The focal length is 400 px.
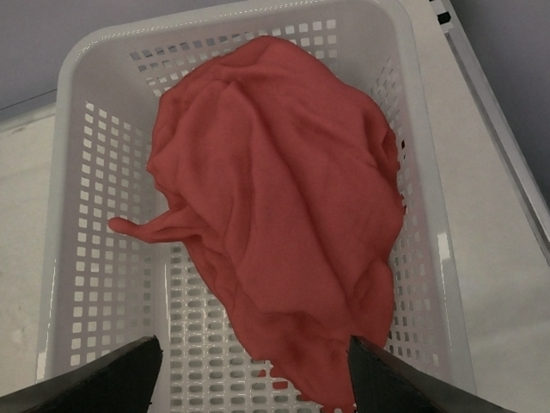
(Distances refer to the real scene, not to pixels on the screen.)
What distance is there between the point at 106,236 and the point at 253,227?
0.136 meters

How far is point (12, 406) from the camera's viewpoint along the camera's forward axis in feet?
0.226

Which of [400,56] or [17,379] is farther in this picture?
[17,379]

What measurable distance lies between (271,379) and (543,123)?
32.5cm

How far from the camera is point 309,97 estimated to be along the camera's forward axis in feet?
0.928

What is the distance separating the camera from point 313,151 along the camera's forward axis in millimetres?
276

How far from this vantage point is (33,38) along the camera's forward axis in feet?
1.224

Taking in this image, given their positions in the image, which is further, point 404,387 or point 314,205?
point 314,205

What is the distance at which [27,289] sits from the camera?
39.1 cm

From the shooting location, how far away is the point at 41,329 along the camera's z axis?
261 millimetres

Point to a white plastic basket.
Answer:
(361,39)

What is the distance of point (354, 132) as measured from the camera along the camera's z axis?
27.4 cm

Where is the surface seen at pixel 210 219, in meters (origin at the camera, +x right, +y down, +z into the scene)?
(-0.043, 0.009, 0.271)

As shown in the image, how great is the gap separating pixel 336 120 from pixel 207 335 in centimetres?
21.1

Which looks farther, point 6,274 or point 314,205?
point 6,274

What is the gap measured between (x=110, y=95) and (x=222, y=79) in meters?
0.103

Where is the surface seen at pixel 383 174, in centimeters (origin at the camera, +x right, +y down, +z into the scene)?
(7.8, -2.3, 28.9)

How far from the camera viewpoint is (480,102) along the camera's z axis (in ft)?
1.286
